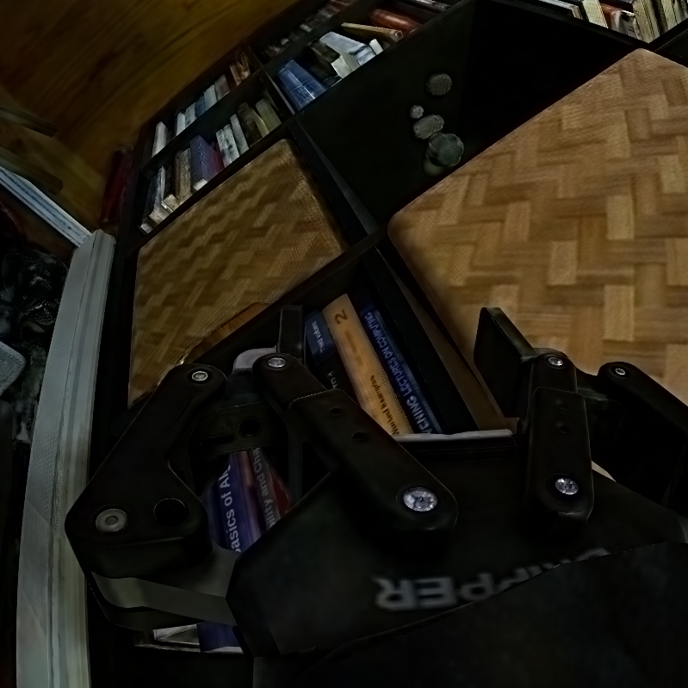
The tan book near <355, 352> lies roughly 238mm from the fingertips.
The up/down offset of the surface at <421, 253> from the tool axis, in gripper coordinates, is 32mm down.
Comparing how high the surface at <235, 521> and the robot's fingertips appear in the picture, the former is lower.
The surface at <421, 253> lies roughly 204mm from the fingertips.
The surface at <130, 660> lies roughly 391mm from the fingertips.
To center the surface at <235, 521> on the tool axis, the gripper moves 89mm left and 234mm down.
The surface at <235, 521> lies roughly 279mm from the fingertips.
